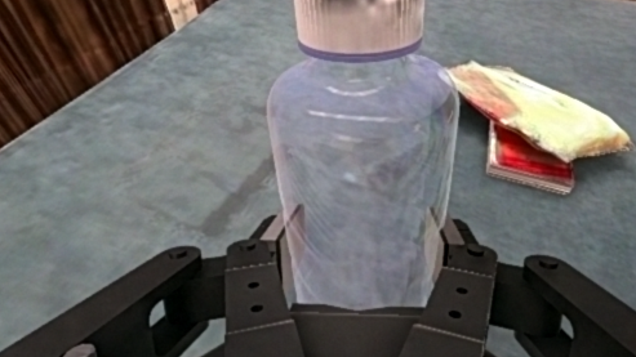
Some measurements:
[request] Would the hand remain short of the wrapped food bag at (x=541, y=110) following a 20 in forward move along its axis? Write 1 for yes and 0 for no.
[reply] 0
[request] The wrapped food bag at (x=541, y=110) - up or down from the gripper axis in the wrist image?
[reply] up
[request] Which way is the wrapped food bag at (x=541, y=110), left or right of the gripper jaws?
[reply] right
